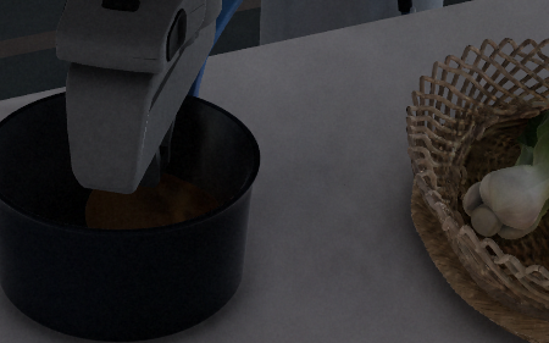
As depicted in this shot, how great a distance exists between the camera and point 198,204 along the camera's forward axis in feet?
3.755

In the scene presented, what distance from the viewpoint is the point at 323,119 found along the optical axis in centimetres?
131.8

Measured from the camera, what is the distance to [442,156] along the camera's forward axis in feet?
3.997

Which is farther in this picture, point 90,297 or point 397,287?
point 397,287

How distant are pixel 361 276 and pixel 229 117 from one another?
133 millimetres

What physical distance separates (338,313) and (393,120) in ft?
0.803

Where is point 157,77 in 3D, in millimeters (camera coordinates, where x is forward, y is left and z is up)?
(1020, 67, 54)

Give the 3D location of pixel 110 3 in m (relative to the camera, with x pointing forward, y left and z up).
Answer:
(1.016, 0.093, 0.096)

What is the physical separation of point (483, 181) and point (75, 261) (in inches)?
11.00

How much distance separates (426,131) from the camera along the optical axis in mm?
1204

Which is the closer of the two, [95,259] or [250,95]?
[95,259]

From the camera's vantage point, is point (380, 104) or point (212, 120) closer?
point (212, 120)

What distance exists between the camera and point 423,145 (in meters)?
1.228

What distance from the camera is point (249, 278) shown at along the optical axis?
1.144 metres

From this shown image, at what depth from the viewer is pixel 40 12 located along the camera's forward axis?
10.058 ft

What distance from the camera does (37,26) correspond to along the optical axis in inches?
119.05

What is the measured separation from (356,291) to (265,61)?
12.04 inches
